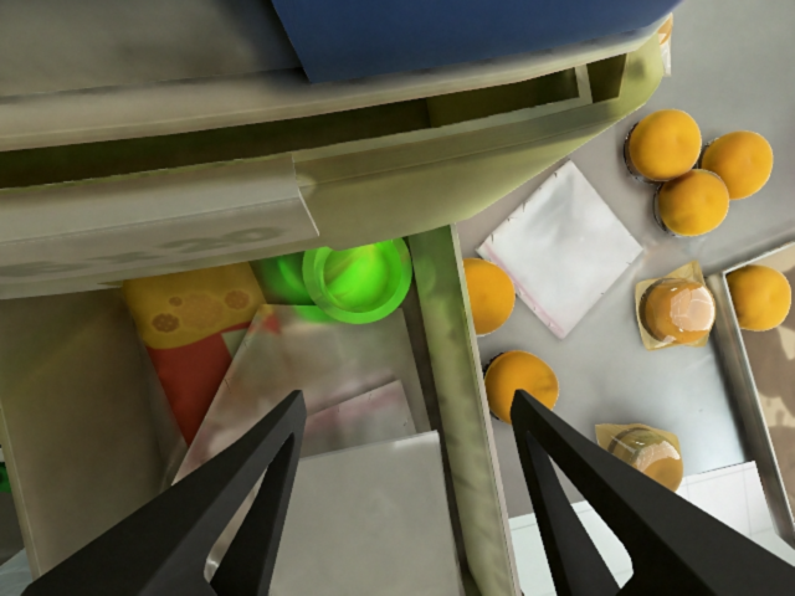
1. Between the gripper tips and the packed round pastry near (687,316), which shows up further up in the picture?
the packed round pastry near (687,316)
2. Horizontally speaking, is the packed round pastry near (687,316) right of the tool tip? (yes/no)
yes
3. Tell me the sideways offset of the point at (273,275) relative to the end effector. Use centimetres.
9.6 centimetres left
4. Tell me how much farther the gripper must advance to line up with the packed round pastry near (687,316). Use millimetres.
around 226 millimetres
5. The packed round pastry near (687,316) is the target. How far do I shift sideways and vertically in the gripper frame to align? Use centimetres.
34.0 centimetres right / 10.8 centimetres down
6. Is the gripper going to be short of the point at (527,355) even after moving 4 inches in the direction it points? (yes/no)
yes
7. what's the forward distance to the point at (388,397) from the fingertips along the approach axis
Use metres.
around 0.067 metres
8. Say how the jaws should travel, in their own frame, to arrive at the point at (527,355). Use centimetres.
14.2 centimetres right / 13.7 centimetres down / 18.8 centimetres forward
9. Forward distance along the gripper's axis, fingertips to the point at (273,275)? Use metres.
around 0.123 metres
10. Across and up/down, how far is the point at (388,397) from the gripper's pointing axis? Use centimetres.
1.1 centimetres left / 7.2 centimetres down
